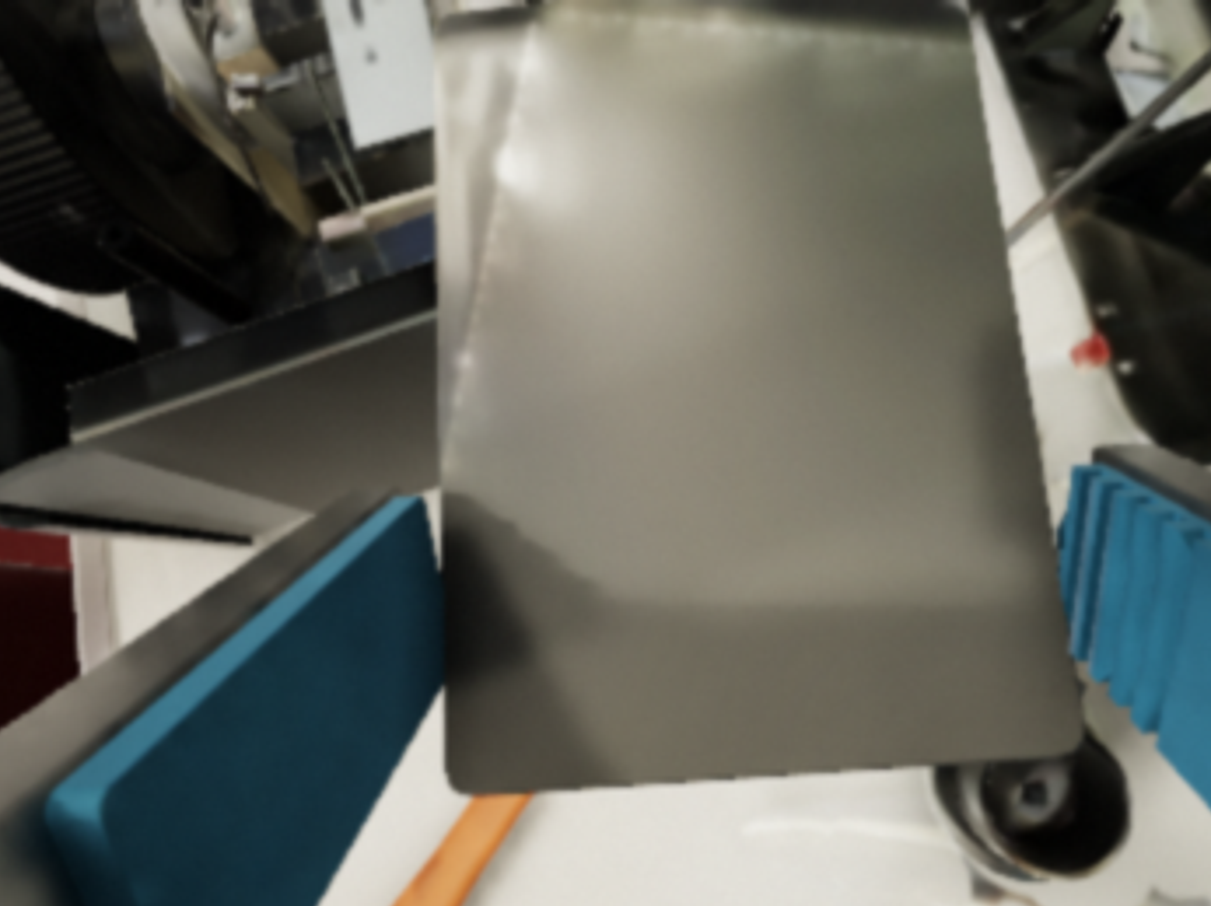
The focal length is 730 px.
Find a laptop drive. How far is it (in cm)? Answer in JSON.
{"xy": [691, 229], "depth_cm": 9.0}
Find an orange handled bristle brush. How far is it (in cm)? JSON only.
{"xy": [446, 876], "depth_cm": 20.2}
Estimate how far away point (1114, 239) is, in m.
0.23
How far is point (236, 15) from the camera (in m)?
0.19
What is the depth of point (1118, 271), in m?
0.22
